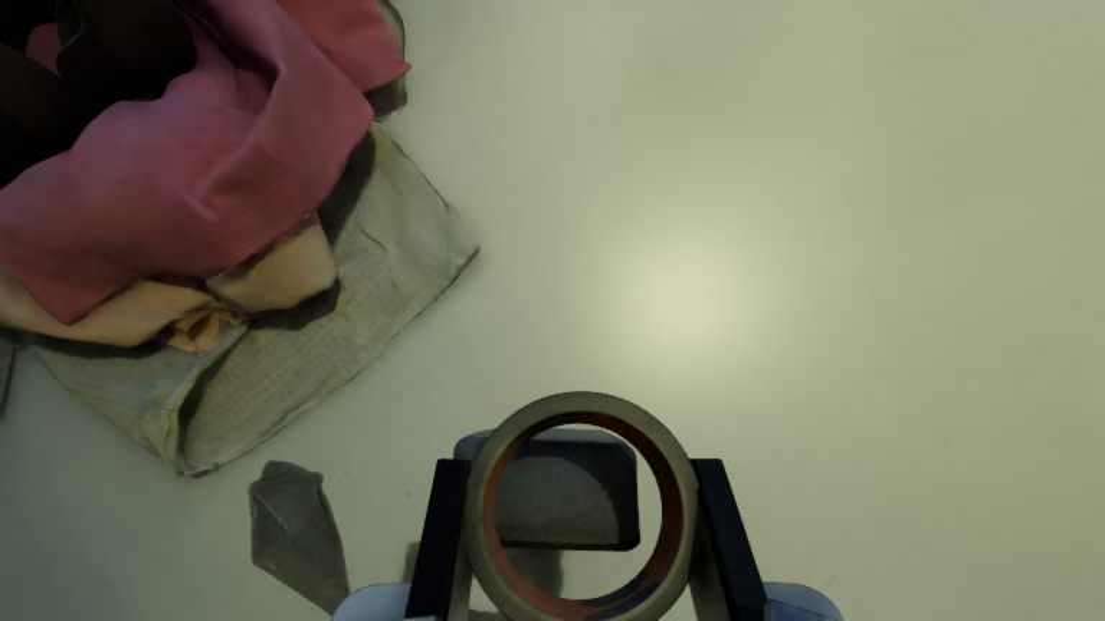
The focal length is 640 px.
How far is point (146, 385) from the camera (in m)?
0.282
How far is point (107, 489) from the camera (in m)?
0.290
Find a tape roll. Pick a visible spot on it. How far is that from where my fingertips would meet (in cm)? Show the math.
Where the fingertips would meet: pixel (579, 486), depth ≈ 13.8 cm
Tape roll: pixel (682, 528), depth ≈ 12.1 cm
Forward = object depth − fingertip depth = 12.1 − 13.8 = -1.7 cm
Right of the fingertips ≈ 1.9 cm
Down from the fingertips ≈ 0.3 cm
Total distance = √(forward² + right² + down²) = √((-1.7)² + 1.9² + 0.3²) = 2.6 cm
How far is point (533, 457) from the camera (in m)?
0.164
